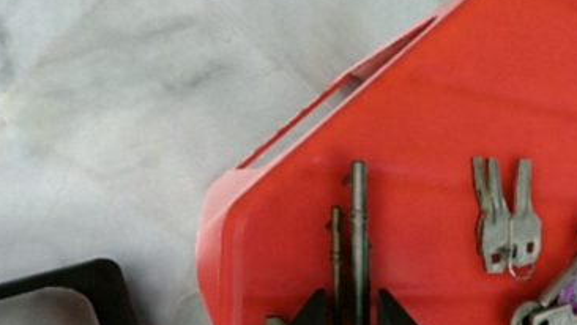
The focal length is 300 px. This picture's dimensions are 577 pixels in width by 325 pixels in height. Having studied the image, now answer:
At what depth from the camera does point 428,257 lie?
0.369 feet

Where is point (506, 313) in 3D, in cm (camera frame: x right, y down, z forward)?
(10.4, 7.1, 11.4)

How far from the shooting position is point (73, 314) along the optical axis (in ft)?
1.177

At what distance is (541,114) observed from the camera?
0.120 m

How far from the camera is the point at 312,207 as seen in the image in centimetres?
11.0

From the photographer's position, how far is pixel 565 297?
0.110 meters

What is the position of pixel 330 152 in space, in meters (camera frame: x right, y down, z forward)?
(0.019, -0.003, 0.112)

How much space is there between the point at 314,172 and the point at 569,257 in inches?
5.33

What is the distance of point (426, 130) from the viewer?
11.5 cm

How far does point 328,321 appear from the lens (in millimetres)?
108

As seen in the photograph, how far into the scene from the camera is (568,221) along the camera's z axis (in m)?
0.119

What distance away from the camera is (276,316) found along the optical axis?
0.104 m

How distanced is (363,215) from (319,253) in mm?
25

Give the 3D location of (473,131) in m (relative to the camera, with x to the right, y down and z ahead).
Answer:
(0.081, -0.013, 0.117)

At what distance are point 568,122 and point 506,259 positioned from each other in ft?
0.239
